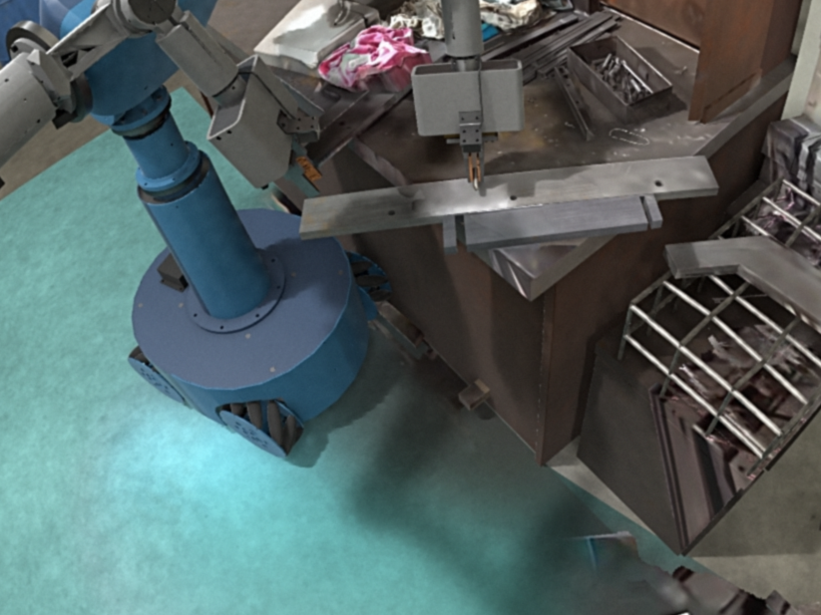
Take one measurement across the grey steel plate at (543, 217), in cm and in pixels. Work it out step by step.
Actual span: about 29.0 cm
Edge pixels: (442, 235), (658, 209)
Span in pixels = sqrt((658 - 442)^2 + (235 - 209)^2) = 218 px
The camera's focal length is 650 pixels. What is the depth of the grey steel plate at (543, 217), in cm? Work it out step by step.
Distance from the camera = focal length * actual span / span in pixels = 650 * 29.0 / 218 = 86.5 cm
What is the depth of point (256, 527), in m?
1.401
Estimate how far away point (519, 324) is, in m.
1.094
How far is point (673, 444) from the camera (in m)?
0.985
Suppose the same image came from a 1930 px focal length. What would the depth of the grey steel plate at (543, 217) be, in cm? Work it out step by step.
Distance from the camera = focal length * actual span / span in pixels = 1930 * 29.0 / 218 = 256.7 cm
